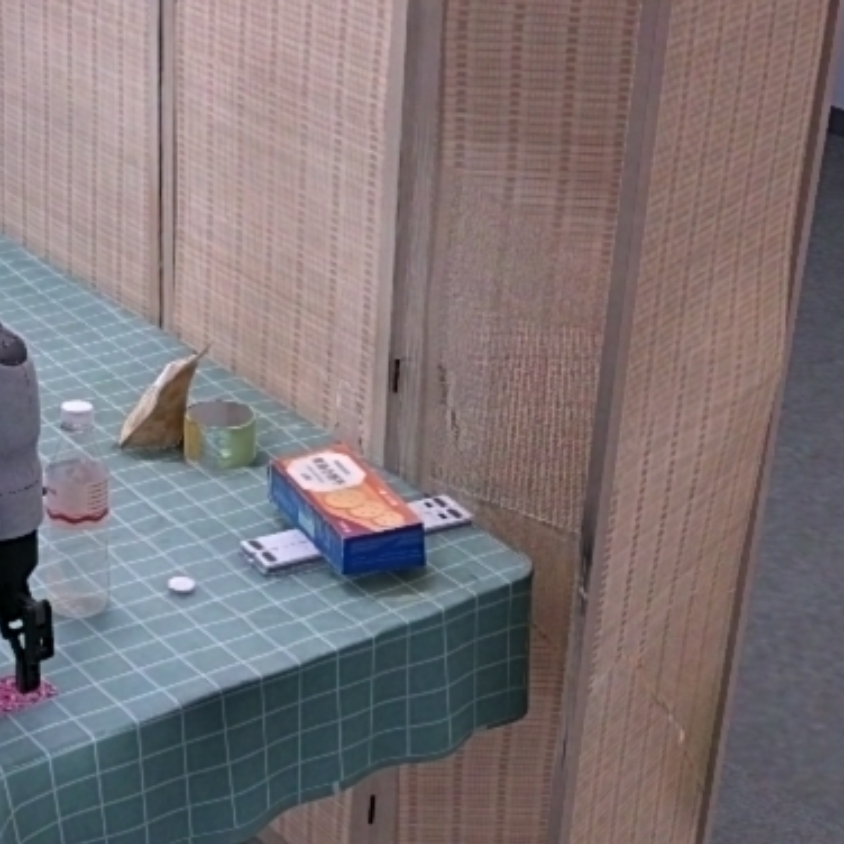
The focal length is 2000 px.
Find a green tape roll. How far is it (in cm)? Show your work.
Position in the image: (216, 420)
Edge pixels: (184, 434), (255, 434)
Apparent size = 255 - 184 = 71 px
Physical size ≈ 8.3 cm
Depth = focal length · physical size / apparent size = 2000 · 8.3 / 71 = 233.8 cm
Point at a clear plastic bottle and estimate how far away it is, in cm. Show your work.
Position in the image: (75, 584)
Edge pixels: (77, 433), (77, 617)
Apparent size = 617 - 433 = 184 px
Physical size ≈ 19.2 cm
Depth = focal length · physical size / apparent size = 2000 · 19.2 / 184 = 208.7 cm
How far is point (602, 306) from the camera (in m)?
2.307
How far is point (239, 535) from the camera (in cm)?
221.0
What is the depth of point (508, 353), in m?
2.332
